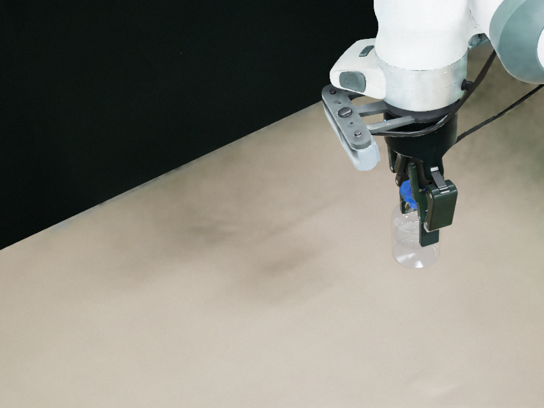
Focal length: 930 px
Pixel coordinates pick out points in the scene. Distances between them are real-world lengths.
| est. distance the spot at pixel (469, 200) to the spot at pixel (169, 269) | 0.44 metres |
| the spot at pixel (469, 200) depth value | 1.33 metres |
| viewer distance to the spot at pixel (543, 301) | 1.17 metres |
| estimated depth of the spot at pixel (467, 310) | 1.17 metres |
